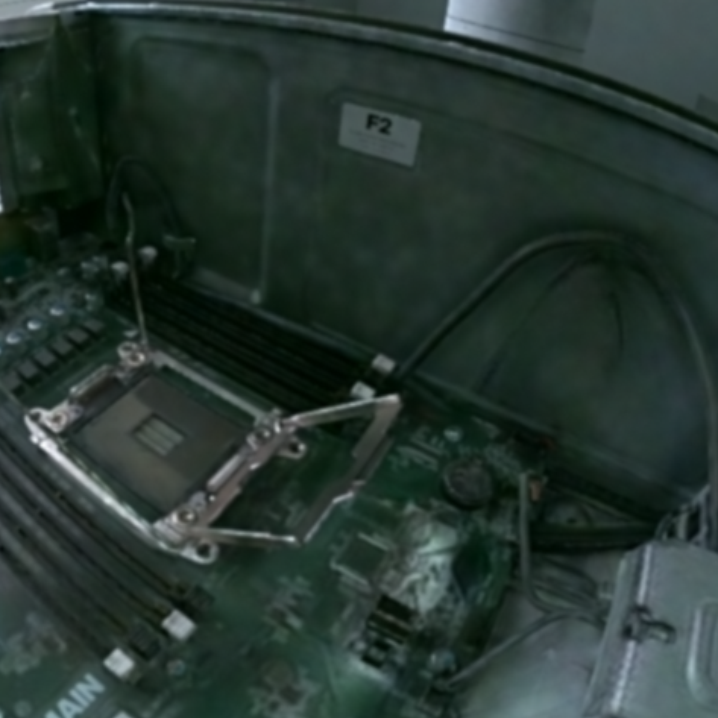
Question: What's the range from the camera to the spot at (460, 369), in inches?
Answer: That's 8.8in.

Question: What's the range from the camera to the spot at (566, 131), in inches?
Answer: That's 5.8in.

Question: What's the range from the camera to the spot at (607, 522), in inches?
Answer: That's 7.9in.

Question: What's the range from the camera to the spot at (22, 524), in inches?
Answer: That's 5.7in.

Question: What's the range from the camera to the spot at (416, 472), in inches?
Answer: That's 8.0in.

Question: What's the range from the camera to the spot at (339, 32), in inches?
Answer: That's 6.1in.

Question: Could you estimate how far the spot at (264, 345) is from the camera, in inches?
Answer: The depth is 9.3in.

